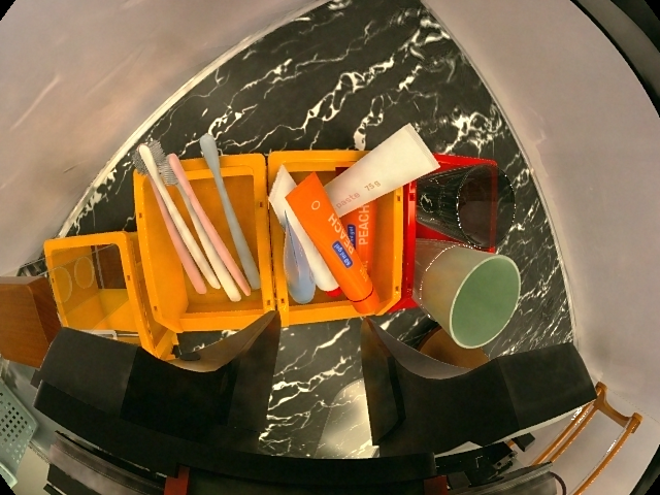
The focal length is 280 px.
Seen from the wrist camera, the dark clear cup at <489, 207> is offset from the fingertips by 174 millimetres to the right.
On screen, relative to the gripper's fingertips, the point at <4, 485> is lower.
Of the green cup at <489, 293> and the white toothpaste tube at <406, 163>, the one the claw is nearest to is the white toothpaste tube.
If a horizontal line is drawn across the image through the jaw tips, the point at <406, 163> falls above it.
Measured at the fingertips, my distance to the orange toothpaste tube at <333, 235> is 108 millimetres.
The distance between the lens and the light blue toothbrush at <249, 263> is 275 millimetres.
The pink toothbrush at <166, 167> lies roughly 149 millimetres from the fingertips.
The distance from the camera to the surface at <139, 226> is 200 millimetres.
